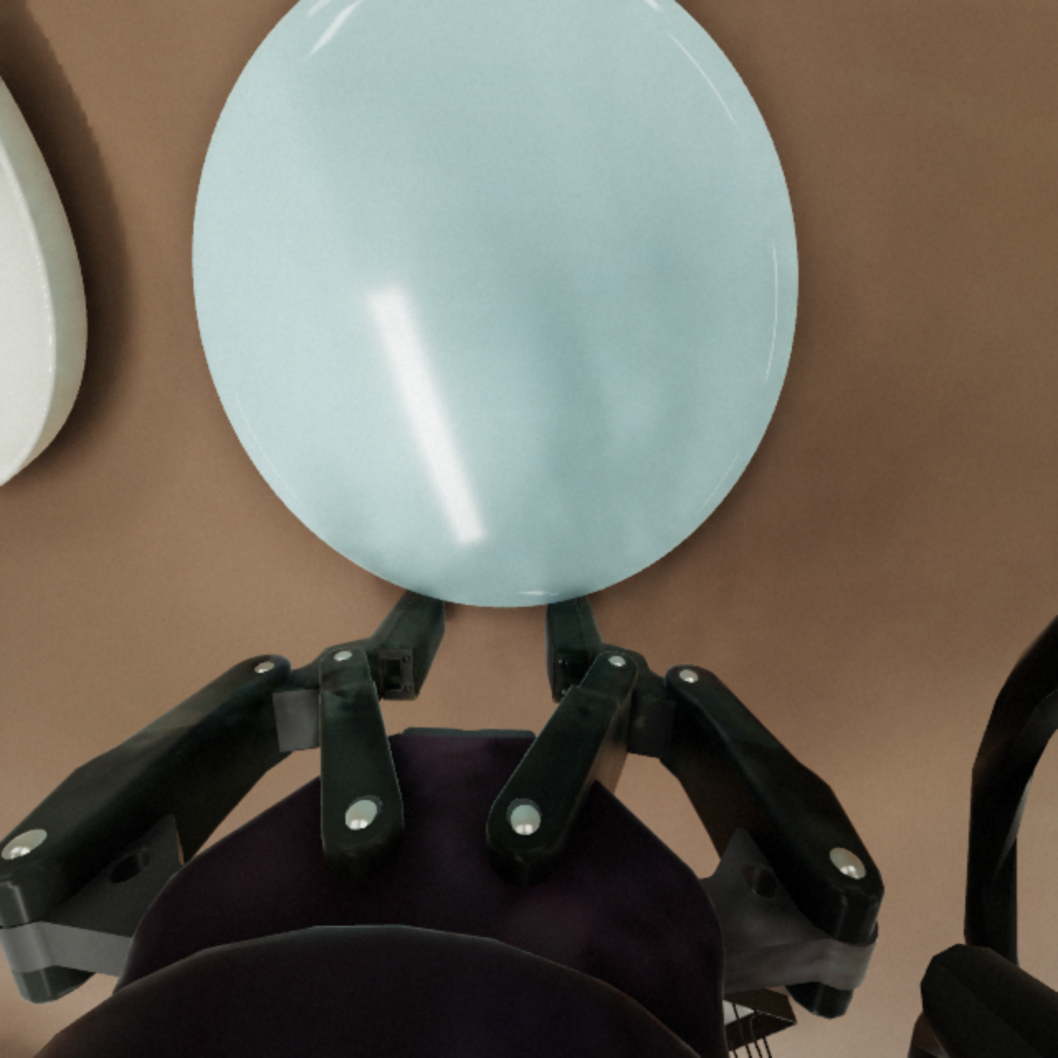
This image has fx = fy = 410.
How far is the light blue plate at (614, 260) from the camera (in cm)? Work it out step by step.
Physical span ≈ 16.0 cm
Edge pixels: (195, 303), (796, 303)
Apparent span = 796 - 195 = 601 px
Depth = focal length * physical span / apparent span = 410 * 16.0 / 601 = 10.9 cm
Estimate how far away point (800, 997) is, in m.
0.065
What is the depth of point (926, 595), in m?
0.177
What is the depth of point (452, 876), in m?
0.061
